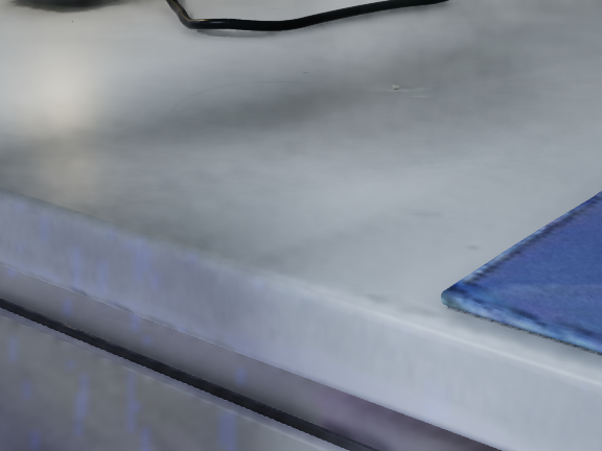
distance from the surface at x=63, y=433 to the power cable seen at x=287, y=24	13.8 inches
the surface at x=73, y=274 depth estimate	17.7 inches
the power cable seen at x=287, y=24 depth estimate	29.5 inches
